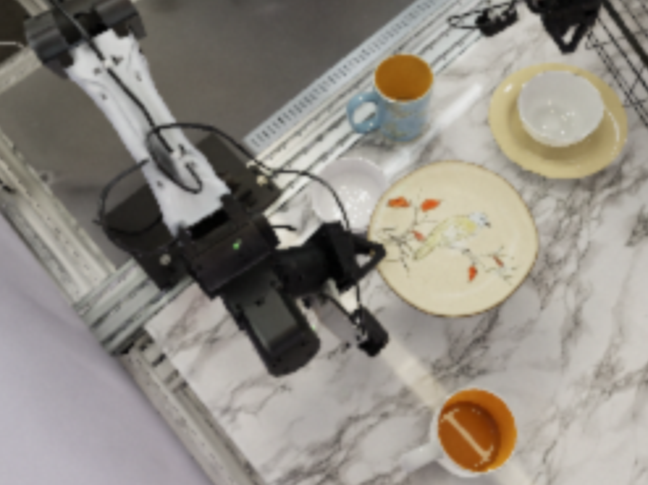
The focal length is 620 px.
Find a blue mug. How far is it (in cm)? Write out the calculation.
Pixel: (400, 116)
Opposite edges: (385, 138), (396, 52)
Apparent size = √((396 - 385)² + (138 - 52)²) = 87 px
Actual size ≈ 12.7 cm
Distance from the camera = focal length · actual size / apparent size = 620 · 12.7 / 87 = 90.5 cm
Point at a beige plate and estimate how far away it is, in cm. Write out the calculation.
Pixel: (476, 226)
Opposite edges: (396, 182), (510, 296)
Apparent size = √((510 - 396)² + (296 - 182)²) = 161 px
Actual size ≈ 19.3 cm
Distance from the camera = focal length · actual size / apparent size = 620 · 19.3 / 161 = 74.3 cm
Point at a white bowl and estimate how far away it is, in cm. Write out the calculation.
Pixel: (567, 116)
Opposite edges: (520, 108), (603, 108)
Apparent size = 603 - 520 = 83 px
Actual size ≈ 11.4 cm
Distance from the camera = focal length · actual size / apparent size = 620 · 11.4 / 83 = 85.2 cm
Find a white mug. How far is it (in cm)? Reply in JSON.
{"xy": [468, 439], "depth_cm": 75.3}
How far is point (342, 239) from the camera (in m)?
0.665
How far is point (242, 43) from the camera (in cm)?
105.3
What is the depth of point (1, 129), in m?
1.008
